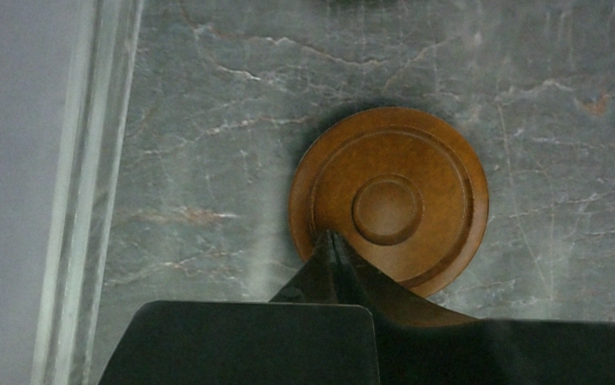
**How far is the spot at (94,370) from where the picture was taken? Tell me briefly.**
0.158 m from the camera.

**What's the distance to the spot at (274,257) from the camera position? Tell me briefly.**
0.150 m, roughly.

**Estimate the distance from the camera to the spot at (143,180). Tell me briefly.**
Somewhere near 0.140 m.

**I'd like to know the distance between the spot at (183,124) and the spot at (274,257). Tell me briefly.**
Approximately 0.092 m.

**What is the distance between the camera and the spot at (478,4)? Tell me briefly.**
Looks like 0.130 m.

